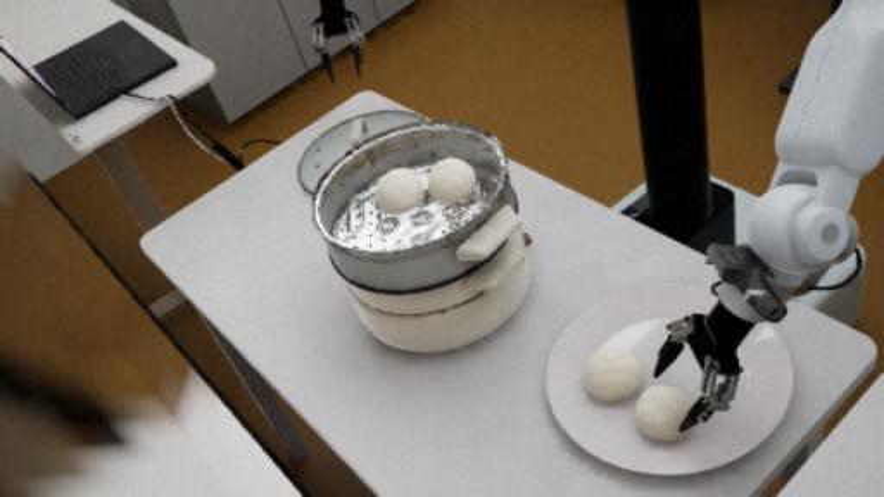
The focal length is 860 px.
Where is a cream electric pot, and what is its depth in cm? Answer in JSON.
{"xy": [384, 313], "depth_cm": 126.1}
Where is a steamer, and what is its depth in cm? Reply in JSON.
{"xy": [473, 235], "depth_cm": 116.2}
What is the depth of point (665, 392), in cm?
107.9
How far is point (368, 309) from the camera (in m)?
1.277
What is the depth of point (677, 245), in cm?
133.4
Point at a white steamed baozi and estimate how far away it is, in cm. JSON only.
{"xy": [663, 416], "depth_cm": 106.6}
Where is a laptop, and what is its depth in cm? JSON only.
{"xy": [121, 68], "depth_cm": 190.9}
